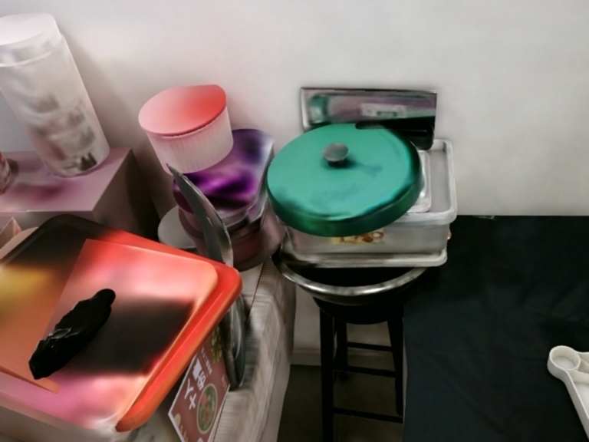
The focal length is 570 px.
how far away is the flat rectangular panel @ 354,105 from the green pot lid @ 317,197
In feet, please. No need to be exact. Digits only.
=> 1
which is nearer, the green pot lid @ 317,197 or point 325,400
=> green pot lid @ 317,197
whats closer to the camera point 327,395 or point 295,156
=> point 295,156
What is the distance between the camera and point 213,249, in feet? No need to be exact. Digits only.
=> 4
